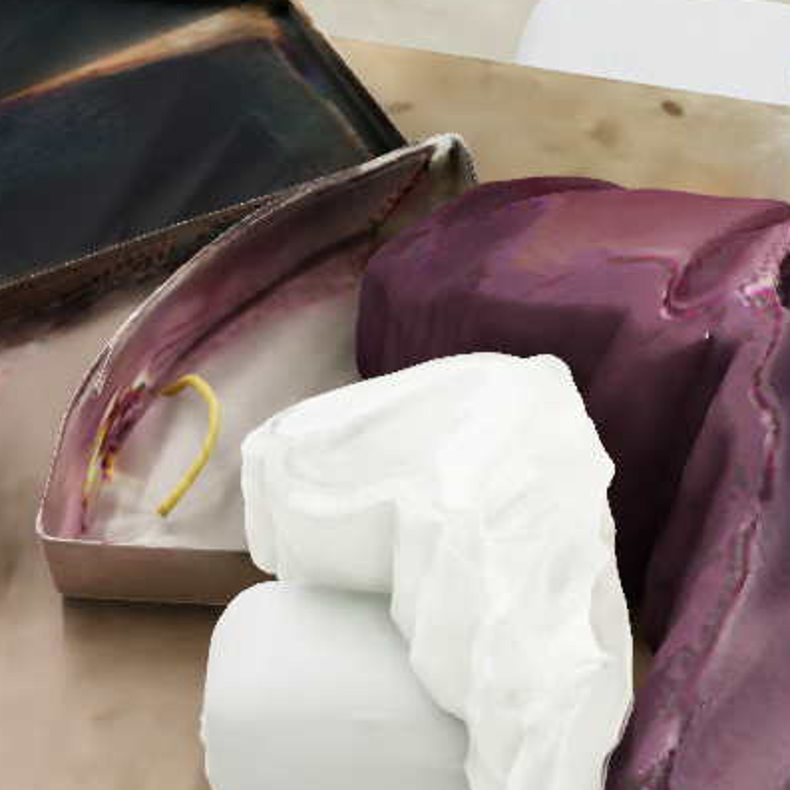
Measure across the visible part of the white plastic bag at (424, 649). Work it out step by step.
Physical span ≈ 13.1 cm
Opposite edges: (217, 623), (632, 676)
Apparent span = √((632 − 217)² + (676 − 623)²) = 418 px
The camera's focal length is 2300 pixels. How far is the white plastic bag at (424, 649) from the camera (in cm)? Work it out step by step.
Distance from the camera = focal length × physical span / apparent span = 2300 × 13.1 / 418 = 72.1 cm
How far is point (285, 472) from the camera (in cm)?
69.8
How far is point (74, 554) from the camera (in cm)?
76.2
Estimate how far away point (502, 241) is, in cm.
78.3
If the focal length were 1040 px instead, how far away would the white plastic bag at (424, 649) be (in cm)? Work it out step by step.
Distance from the camera = focal length × physical span / apparent span = 1040 × 13.1 / 418 = 32.6 cm
